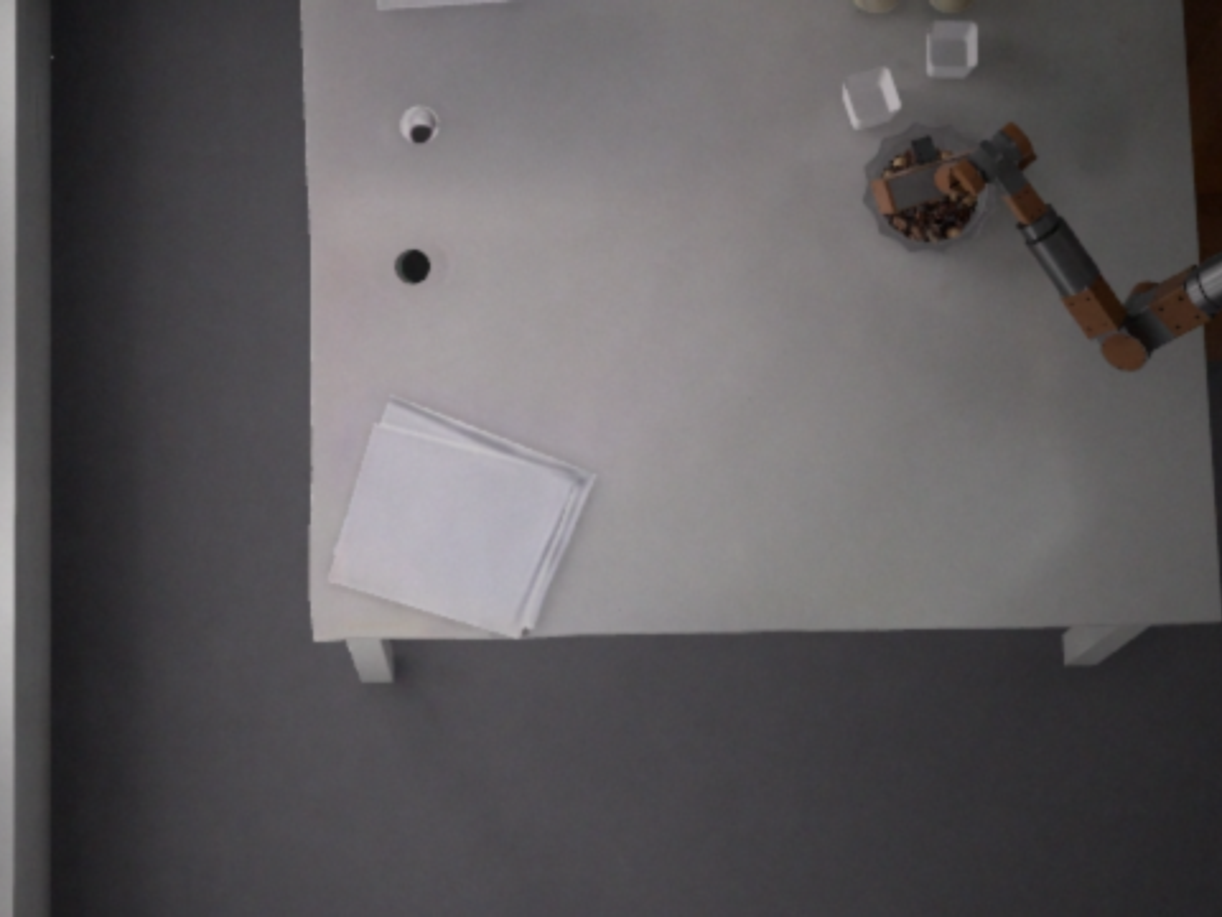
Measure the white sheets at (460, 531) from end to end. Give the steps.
Physical size ≈ 27.3 cm
Edge pixels: (351, 499), (547, 557)
Size in the image = sqrt((547 - 351)^2 + (557 - 499)^2) = 204 px
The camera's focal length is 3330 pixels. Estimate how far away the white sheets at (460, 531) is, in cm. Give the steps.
Distance = focal length * physical size / size in the image = 3330 * 27.3 / 204 = 445.6 cm
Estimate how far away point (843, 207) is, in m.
4.502
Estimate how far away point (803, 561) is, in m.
4.414
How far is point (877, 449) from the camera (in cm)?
444.0
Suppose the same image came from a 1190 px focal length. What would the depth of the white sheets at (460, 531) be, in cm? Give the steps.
Distance = focal length * physical size / size in the image = 1190 * 27.3 / 204 = 159.2 cm
